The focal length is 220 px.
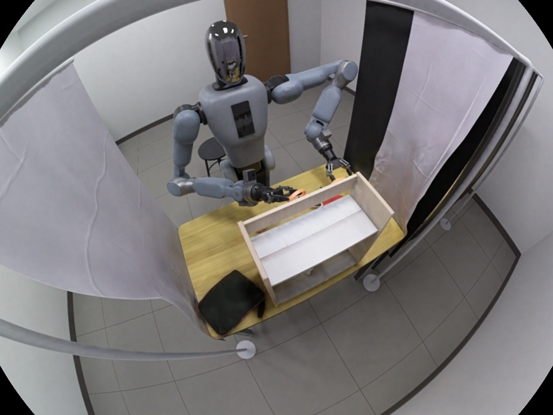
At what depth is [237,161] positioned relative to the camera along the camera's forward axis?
3.146 ft

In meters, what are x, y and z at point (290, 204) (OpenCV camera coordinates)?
(0.037, -0.008, 0.603)

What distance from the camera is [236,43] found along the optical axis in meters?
0.553

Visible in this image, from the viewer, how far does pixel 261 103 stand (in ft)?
2.580

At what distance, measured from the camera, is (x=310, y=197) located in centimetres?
62.0

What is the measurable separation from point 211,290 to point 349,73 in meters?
1.130

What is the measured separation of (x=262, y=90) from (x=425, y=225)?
42.23 inches

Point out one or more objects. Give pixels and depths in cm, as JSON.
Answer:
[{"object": "wooden rack", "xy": [361, 213], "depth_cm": 69.2}, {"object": "black case", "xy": [243, 297], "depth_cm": 82.2}]

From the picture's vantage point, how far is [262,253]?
2.090 ft

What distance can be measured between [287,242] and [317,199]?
15.7 centimetres

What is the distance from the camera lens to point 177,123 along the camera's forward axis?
0.726 meters

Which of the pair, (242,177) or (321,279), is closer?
(321,279)

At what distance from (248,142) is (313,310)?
1228mm

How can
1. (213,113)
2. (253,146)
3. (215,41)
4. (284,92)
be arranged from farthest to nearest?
(253,146) > (284,92) > (213,113) > (215,41)

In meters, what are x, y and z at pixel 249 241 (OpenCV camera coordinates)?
(-0.069, 0.085, 0.544)

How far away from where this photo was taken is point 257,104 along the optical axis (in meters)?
0.778

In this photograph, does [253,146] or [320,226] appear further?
[253,146]

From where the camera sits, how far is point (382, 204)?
1.916 ft
